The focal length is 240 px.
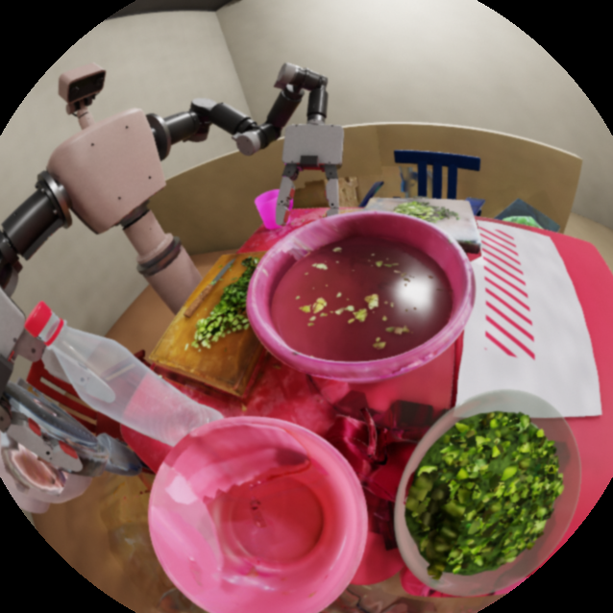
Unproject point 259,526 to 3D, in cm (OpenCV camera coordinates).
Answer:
(-6.1, 28.7, 21.9)

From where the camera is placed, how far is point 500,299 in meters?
0.358

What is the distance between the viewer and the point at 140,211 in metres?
0.505

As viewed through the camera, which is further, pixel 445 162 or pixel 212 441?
pixel 445 162

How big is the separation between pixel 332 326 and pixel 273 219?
0.481 metres

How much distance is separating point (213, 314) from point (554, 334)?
2.156 feet

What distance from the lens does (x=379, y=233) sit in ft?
1.541

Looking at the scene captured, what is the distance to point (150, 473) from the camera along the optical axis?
2.990 ft

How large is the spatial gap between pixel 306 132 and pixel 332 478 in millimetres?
673

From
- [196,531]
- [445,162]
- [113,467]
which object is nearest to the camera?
[196,531]

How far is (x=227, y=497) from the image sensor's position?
24.8cm

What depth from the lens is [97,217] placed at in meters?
0.385

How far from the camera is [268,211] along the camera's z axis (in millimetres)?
682

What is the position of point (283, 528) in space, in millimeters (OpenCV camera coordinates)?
(-29, 282, 213)

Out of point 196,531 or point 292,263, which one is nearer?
point 196,531

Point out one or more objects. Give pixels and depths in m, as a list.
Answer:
- clear plastic bottle (106,381): 0.155 m
- light brown wooden cutting board (247,348): 0.401 m
- chopped greens (467,518): 0.141 m
- pink plastic bowl (215,489): 0.248 m

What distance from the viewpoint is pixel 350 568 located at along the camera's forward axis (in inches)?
4.23

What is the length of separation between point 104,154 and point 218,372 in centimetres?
55.1
